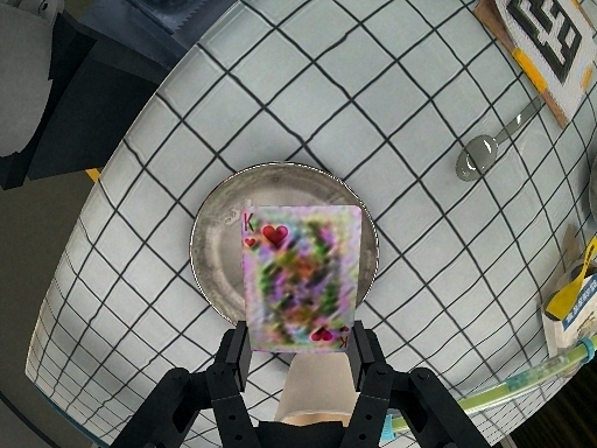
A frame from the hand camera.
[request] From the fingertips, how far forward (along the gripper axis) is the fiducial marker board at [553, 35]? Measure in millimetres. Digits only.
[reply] 68
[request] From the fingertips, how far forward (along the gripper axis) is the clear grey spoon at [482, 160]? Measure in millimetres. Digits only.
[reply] 68
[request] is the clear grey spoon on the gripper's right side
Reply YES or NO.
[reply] YES.
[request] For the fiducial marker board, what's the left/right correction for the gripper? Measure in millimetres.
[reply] 249 right
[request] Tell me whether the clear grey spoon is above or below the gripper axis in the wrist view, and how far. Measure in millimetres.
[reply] 100 up
